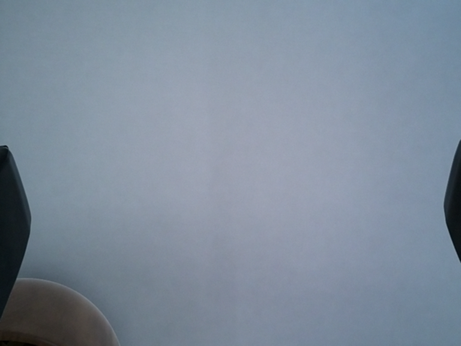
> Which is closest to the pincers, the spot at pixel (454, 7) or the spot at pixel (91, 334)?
the spot at pixel (91, 334)
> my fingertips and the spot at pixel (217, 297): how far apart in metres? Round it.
0.13 meters
